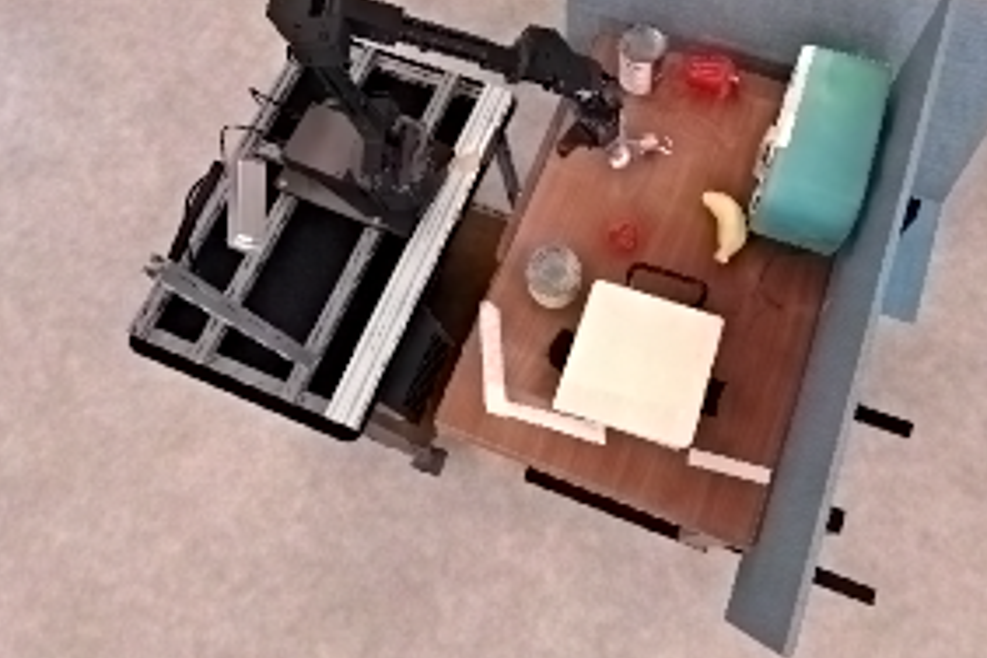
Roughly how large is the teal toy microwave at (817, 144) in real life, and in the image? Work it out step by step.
Real span ≈ 23.1 cm
Edge pixels: (793, 244), (841, 53)
Span in the image = √((841 − 793)² + (244 − 53)²) = 197 px
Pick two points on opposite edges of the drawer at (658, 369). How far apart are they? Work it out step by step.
Real span ≈ 20.9 cm
Edge pixels: (557, 337), (723, 390)
Span in the image = √((723 − 557)² + (390 − 337)²) = 174 px
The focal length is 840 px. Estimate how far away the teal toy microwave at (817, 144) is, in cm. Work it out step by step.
Distance = focal length × real span / span in the image = 840 × 23.1 / 197 = 98.5 cm
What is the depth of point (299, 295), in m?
1.107
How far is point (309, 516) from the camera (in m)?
1.603
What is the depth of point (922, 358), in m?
1.645
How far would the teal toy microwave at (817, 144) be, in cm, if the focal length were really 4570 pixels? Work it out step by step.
Distance = focal length × real span / span in the image = 4570 × 23.1 / 197 = 535.9 cm
